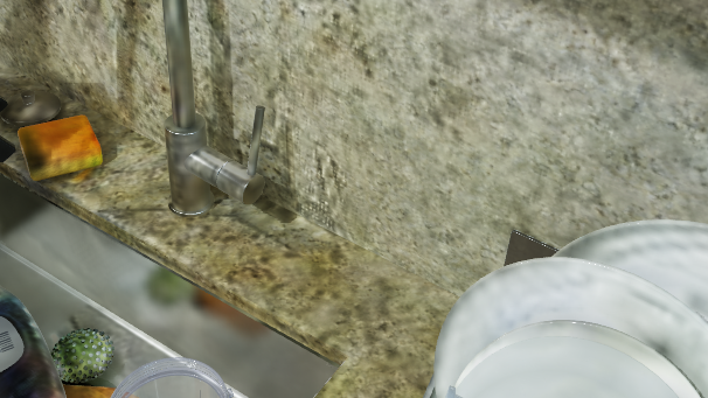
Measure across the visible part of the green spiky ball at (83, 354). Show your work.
Real span ≈ 5.7 cm
Opposite edges: (75, 331), (93, 379)
Span in pixels = √((93 − 75)² + (379 − 331)²) = 51 px
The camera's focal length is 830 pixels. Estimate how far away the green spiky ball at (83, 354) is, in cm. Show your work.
Depth = focal length × real span ÷ span in pixels = 830 × 5.7 ÷ 51 = 92.8 cm
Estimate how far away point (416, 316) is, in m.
0.790
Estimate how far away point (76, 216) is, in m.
0.891
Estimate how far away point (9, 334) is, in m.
0.841
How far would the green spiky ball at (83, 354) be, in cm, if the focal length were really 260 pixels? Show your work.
Depth = focal length × real span ÷ span in pixels = 260 × 5.7 ÷ 51 = 29.1 cm
